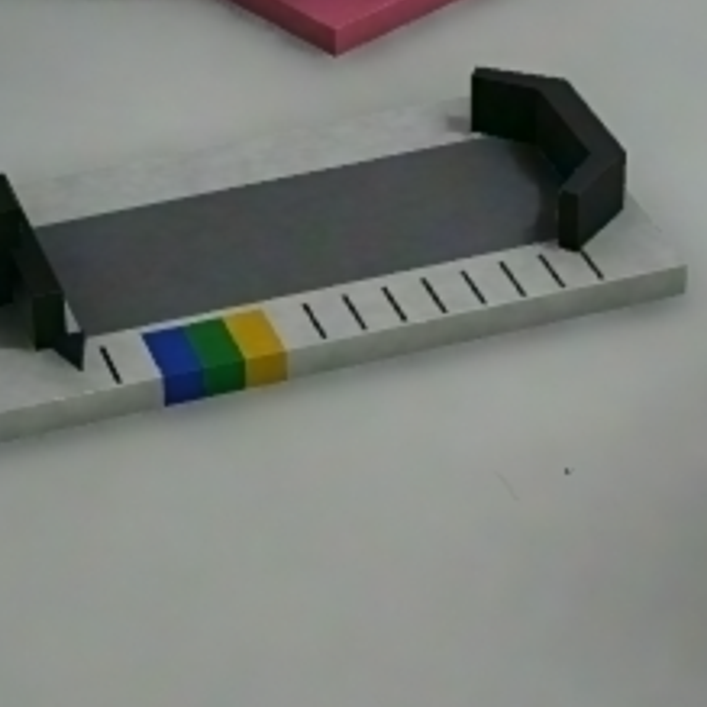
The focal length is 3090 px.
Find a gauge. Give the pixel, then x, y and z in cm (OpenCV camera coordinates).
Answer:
(305,234), at (-1.1, -2.6, 68.3)

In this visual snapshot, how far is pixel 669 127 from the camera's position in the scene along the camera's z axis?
73.4 cm

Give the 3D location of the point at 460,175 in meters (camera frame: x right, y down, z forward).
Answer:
(0.024, -0.040, 0.702)

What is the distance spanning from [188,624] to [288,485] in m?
0.05

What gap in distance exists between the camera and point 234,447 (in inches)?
24.94

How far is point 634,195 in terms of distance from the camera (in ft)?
2.33

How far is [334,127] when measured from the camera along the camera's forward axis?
720 millimetres

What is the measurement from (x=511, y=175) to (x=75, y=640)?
0.17 meters

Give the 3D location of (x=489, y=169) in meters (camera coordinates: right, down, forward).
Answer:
(0.031, -0.042, 0.704)

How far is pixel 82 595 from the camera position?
595 mm

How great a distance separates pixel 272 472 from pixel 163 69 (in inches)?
6.57

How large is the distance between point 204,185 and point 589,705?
18.4 centimetres

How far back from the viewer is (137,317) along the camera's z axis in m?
0.66

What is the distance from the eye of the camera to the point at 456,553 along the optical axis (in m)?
0.60

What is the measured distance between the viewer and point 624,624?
0.59 meters
